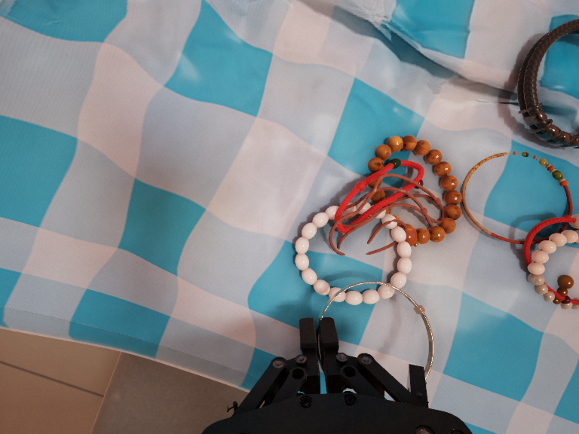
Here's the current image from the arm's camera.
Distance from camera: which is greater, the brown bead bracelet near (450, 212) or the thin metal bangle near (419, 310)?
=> The brown bead bracelet
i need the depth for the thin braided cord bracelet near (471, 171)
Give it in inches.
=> 7.8 inches
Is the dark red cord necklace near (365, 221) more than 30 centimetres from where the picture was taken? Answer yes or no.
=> No
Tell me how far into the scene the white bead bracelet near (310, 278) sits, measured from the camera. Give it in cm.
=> 17.5 centimetres
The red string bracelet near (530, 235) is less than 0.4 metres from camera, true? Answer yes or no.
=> Yes
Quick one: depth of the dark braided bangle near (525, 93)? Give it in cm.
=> 18.1 centimetres
